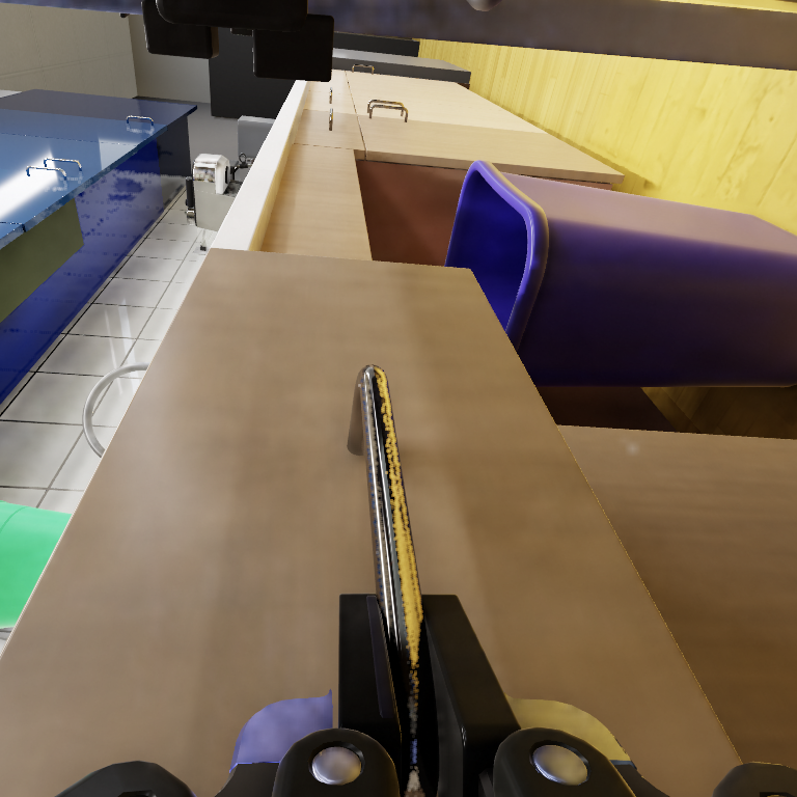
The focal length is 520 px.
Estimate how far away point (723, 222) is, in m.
0.807
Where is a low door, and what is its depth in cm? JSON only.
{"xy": [380, 145], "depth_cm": 116.8}
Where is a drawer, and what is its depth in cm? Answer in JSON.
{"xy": [325, 102], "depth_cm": 166.0}
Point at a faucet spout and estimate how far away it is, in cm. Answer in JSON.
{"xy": [97, 446], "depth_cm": 101.7}
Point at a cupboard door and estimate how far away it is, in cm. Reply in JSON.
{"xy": [99, 162], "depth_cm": 166.8}
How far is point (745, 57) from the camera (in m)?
0.182
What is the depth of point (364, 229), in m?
0.694
